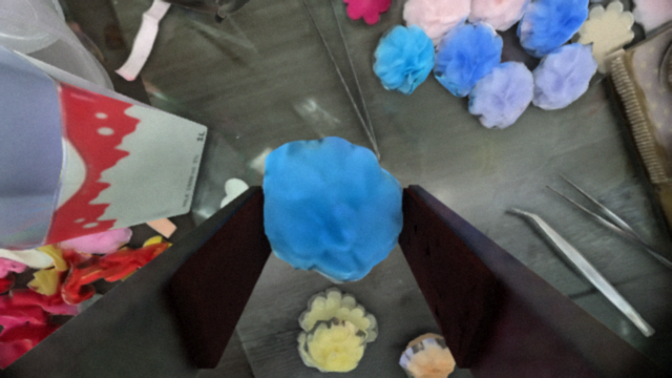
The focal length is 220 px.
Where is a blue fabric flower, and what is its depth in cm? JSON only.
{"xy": [348, 210], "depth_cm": 6.5}
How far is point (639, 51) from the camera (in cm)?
16.9
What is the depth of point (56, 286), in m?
0.184
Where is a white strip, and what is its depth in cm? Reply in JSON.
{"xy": [145, 35], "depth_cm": 17.5}
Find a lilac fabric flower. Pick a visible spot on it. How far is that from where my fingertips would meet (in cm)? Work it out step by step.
Where the fingertips would meet: at (335, 216), depth ≈ 7.7 cm
Lilac fabric flower: at (564, 74), depth ≈ 17.1 cm
Forward = object depth - fingertip depth = 17.1 - 7.7 = 9.4 cm
Right of the fingertips ≈ 18.0 cm
Down from the fingertips ≈ -10.0 cm
Total distance = √(forward² + right² + down²) = √(9.4² + 18.0² + (-10.0)²) = 22.6 cm
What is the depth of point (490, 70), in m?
0.172
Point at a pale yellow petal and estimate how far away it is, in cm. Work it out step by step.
Pixel: (354, 315)
Edges: (342, 307), (367, 328)
Size in pixels = √((367 - 342)² + (328 - 307)²) = 33 px
Real size ≈ 3.0 cm
Distance = focal length · real size / size in pixels = 220 · 3.0 / 33 = 20.0 cm
